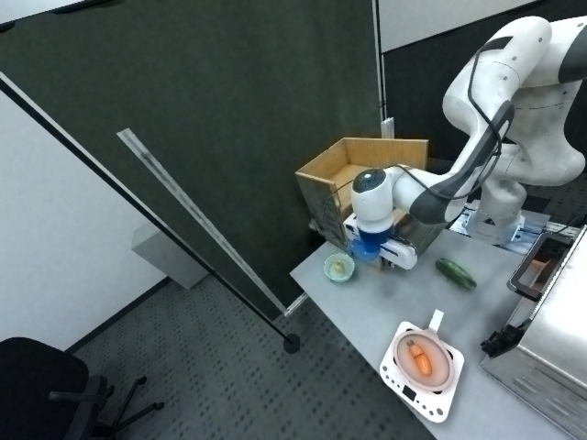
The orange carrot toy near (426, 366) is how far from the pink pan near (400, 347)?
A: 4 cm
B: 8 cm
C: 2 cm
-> B
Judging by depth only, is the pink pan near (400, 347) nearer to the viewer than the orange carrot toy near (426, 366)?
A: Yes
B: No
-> B
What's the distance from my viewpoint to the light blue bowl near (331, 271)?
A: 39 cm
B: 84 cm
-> B
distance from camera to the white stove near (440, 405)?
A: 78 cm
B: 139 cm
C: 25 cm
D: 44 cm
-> D
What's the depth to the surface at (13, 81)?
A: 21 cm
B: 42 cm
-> B
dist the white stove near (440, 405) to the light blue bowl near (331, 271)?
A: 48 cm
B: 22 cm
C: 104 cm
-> A
